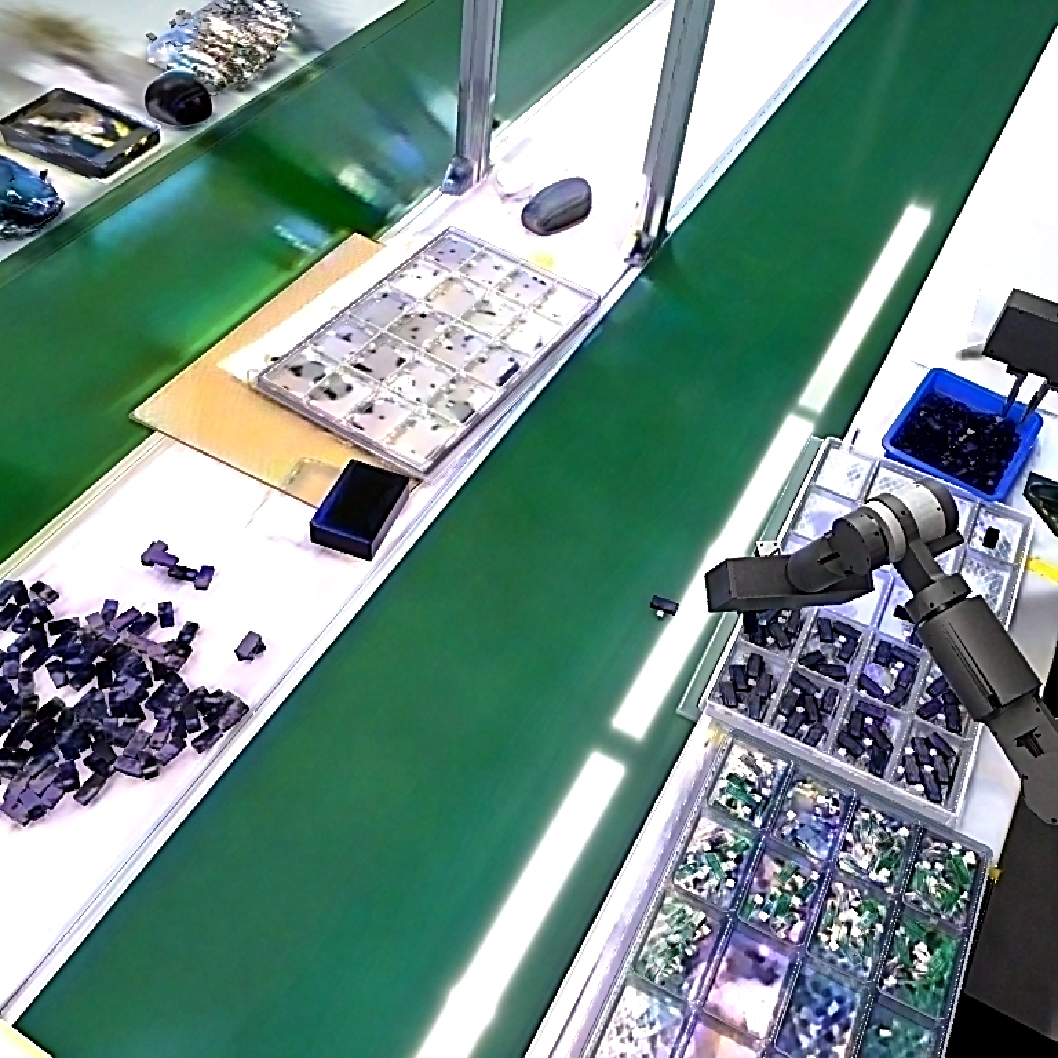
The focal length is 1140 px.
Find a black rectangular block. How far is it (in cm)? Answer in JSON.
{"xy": [351, 499], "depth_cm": 141.5}
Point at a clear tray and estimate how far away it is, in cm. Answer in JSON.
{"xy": [858, 1011], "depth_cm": 107.1}
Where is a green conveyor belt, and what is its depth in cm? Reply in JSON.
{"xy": [509, 644], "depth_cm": 134.8}
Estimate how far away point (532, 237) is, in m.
1.890
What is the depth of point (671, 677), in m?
1.340
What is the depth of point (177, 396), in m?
1.553
